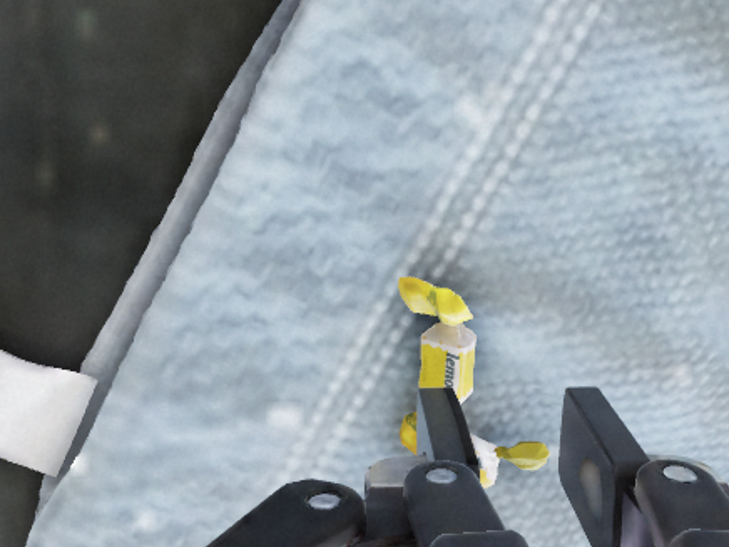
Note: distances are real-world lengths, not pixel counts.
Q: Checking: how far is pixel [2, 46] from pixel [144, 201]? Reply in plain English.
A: It's about 2.0 inches.
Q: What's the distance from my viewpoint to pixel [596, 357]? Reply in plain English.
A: 9.0 inches.
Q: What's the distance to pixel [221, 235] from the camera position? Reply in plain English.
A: Depth: 8.6 inches.
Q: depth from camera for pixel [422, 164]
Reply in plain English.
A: Its depth is about 8.6 inches.
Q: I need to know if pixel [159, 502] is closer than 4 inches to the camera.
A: No
